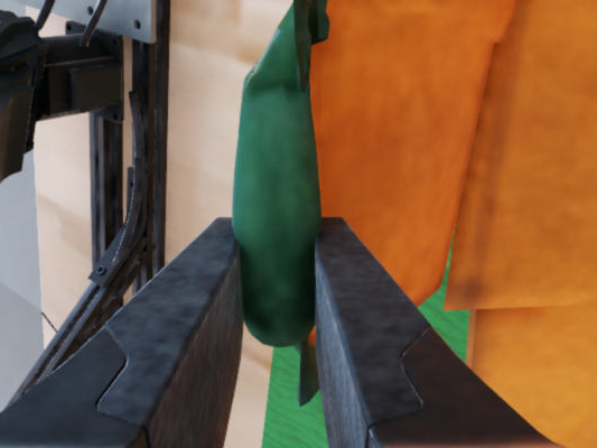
farther from lens, the spot at [105, 314] or the spot at [374, 369]: The spot at [105, 314].
3D dist the spot at [395, 227] to the spot at [24, 416]: 9.8 cm.
lens-to-spot at [423, 363] distance: 8.1 cm.
the spot at [24, 416] distance to camera: 7.4 cm.
farther from camera (the spot at [65, 306] vs the spot at [300, 157]): The spot at [65, 306].
